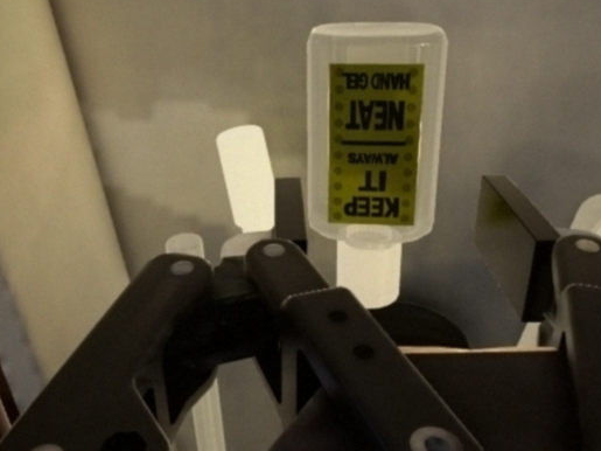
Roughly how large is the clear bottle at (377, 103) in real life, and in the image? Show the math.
Real span ≈ 7.4 cm
Opposite edges: (377, 22), (377, 249)
Span in pixels = 249 − 22 = 227 px
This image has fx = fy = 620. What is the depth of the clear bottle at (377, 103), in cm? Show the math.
Depth = focal length × real span ÷ span in pixels = 620 × 7.4 ÷ 227 = 20.2 cm
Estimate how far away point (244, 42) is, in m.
0.22
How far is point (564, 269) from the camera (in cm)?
11.8
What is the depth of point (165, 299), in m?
0.11
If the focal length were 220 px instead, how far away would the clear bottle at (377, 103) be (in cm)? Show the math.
Depth = focal length × real span ÷ span in pixels = 220 × 7.4 ÷ 227 = 7.2 cm
